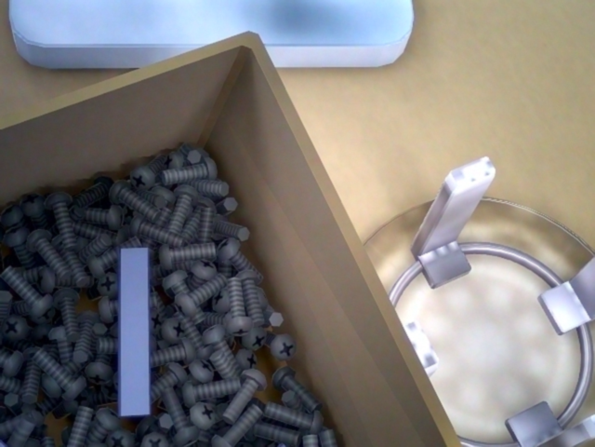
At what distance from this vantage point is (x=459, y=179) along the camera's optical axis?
33.3 centimetres

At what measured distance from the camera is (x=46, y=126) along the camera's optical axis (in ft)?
0.948

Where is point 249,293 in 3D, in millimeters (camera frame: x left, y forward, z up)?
(15, 342, -22)

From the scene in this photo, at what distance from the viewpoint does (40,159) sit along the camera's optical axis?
0.318 meters

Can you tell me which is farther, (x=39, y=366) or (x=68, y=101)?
(x=39, y=366)

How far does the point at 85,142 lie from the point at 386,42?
0.130 metres

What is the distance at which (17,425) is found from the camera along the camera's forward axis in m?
0.323

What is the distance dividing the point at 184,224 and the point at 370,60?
0.333 ft

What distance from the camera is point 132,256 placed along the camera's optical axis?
0.335 m

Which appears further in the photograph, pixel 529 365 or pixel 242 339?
pixel 529 365

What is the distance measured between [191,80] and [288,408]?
0.331 feet

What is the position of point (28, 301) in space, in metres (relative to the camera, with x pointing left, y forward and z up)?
(0.081, 0.335, -0.023)

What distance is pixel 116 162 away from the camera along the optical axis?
35.8 centimetres

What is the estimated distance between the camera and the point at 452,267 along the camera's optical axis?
0.380 metres

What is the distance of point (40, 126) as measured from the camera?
287mm

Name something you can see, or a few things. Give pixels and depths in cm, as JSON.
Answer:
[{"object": "rectangular bar", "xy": [131, 369], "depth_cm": 32.1}]

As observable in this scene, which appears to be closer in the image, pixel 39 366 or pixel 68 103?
pixel 68 103

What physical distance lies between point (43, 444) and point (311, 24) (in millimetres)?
176
